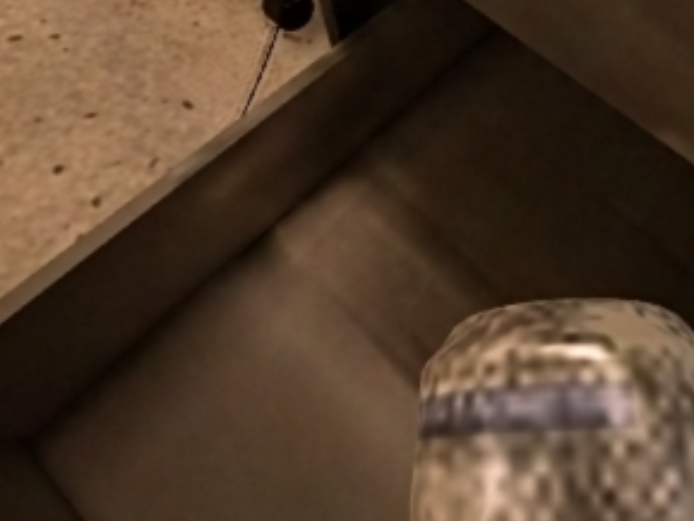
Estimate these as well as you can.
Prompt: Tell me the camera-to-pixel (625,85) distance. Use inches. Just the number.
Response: 7.2

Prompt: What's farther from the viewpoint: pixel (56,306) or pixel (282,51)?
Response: pixel (282,51)

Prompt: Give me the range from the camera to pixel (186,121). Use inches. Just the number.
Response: 28.5

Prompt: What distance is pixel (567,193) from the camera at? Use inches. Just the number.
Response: 17.6

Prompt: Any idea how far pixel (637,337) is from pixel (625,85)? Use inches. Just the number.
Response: 6.2

